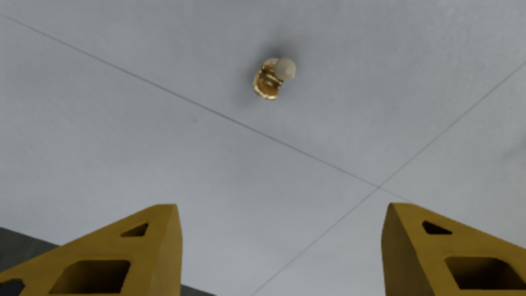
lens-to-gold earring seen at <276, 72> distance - 15.2 cm
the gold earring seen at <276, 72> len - 1.5 cm
